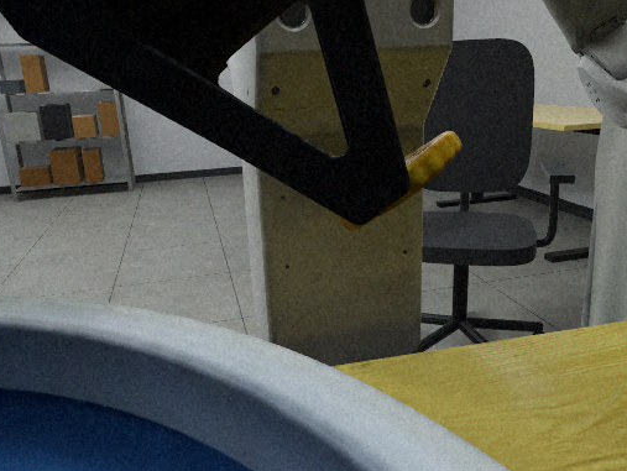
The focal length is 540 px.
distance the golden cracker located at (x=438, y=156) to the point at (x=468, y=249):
1628 mm
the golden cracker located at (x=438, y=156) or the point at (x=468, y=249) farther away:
the point at (x=468, y=249)
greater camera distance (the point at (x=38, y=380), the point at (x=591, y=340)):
the point at (x=591, y=340)
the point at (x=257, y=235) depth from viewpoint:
602 mm
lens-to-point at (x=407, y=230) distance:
603 mm
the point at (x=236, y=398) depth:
76 mm
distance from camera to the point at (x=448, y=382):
518 mm
